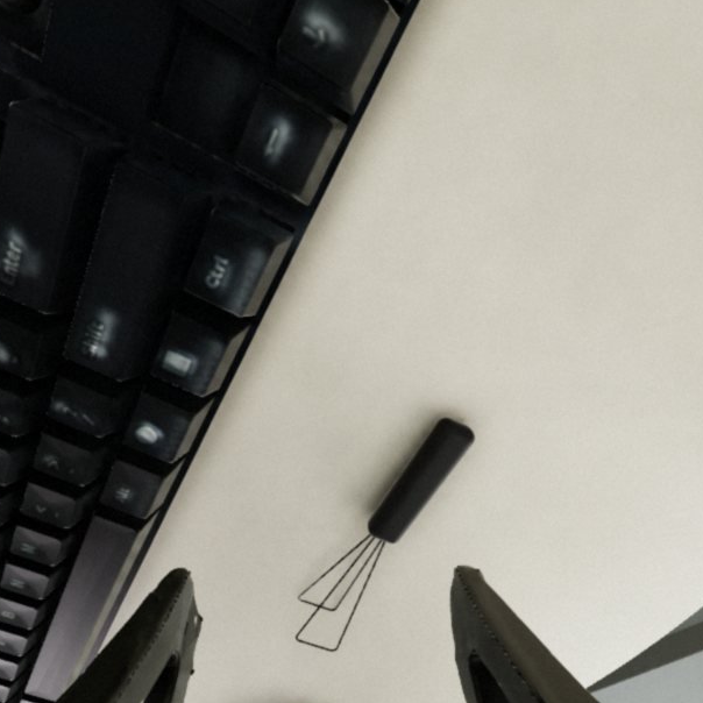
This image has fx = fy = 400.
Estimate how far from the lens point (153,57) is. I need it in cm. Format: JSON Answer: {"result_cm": 7.5}
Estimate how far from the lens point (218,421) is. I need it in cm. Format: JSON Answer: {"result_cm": 13.1}
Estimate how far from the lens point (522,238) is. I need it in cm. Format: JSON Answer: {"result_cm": 11.2}
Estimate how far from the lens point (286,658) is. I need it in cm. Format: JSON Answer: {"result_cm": 18.9}
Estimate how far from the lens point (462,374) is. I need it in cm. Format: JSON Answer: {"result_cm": 12.8}
